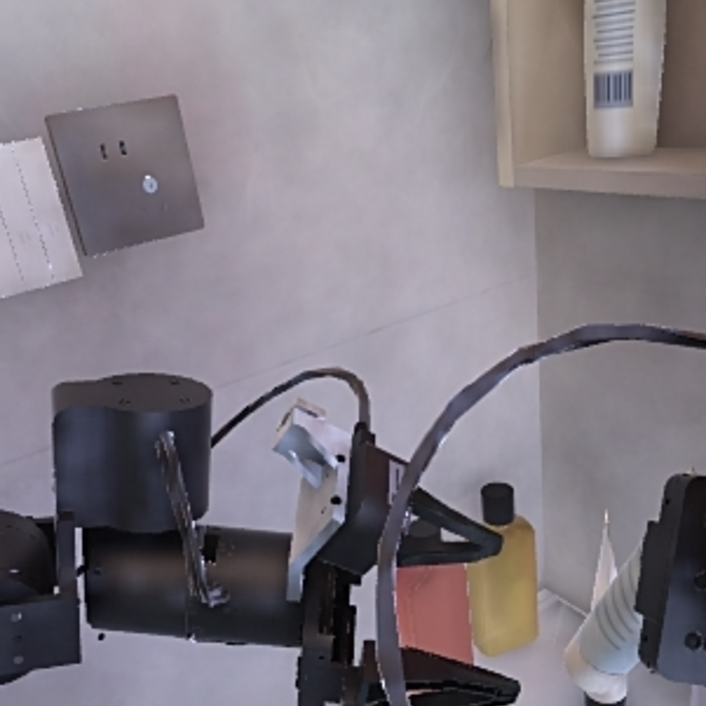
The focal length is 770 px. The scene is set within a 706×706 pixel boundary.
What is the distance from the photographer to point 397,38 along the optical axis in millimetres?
624

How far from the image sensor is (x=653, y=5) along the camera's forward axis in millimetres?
552

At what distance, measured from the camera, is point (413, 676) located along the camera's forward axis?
315mm

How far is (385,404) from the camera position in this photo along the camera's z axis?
0.695 metres

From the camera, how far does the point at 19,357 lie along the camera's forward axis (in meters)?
0.510

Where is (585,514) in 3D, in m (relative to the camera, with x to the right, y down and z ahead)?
(0.244, 0.175, 0.800)

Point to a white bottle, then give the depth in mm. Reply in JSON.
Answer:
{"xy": [634, 24], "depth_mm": 559}

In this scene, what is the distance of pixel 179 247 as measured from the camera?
0.558 meters

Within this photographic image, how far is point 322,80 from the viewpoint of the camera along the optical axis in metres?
0.595

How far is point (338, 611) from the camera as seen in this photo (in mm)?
369

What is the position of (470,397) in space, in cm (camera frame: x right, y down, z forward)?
(3.4, 1.5, 22.7)
